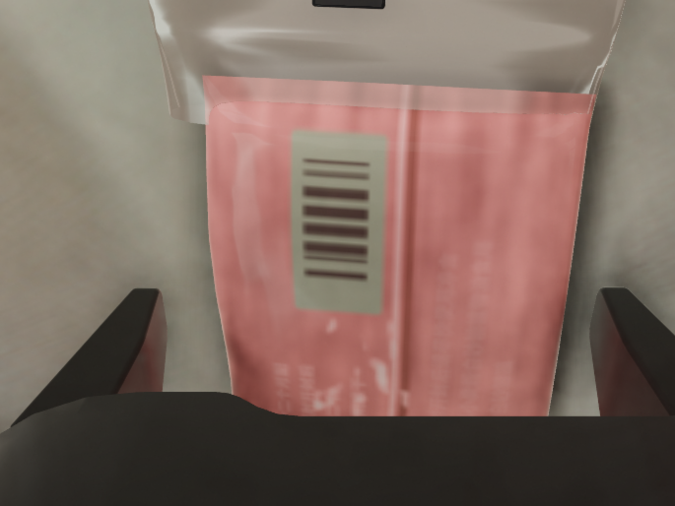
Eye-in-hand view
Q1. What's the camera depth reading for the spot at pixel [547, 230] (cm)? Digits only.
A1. 14.1

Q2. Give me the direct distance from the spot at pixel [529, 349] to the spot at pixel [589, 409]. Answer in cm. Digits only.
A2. 2.7

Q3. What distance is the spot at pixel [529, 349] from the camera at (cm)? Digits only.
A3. 15.1

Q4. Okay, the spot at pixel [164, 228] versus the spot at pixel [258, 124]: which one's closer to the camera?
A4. spot at pixel [258, 124]

